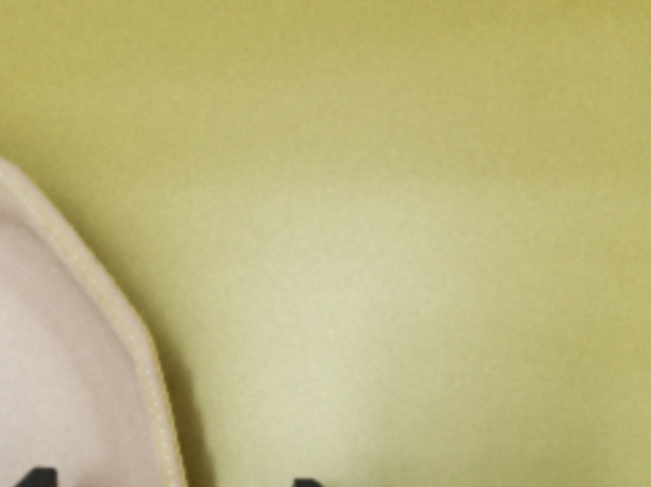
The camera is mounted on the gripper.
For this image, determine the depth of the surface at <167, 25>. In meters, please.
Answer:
About 0.138 m from the camera.
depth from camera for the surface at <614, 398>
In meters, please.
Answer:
Around 0.118 m.
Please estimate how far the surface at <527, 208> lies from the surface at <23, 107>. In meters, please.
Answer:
I get 0.081 m.
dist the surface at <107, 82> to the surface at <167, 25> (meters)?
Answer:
Straight line: 0.014 m.
